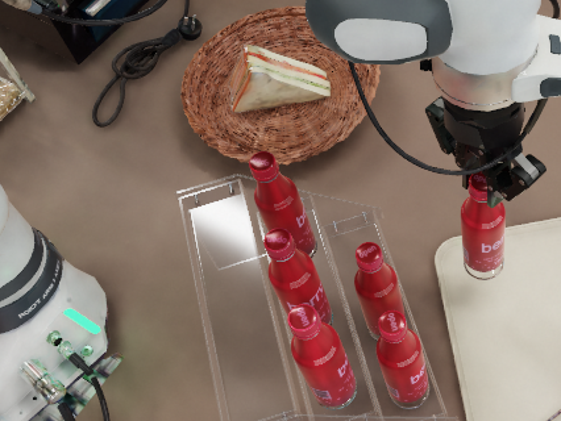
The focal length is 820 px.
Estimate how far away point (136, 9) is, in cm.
138.8
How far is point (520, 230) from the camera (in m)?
1.075
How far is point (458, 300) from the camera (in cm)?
103.3
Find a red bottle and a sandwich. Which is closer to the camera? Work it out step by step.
Red bottle: pixel (325, 375), depth: about 81.1 cm
Sandwich: pixel (271, 75), depth: about 114.9 cm
Depths: 81.1 < 114.9
Answer: red bottle
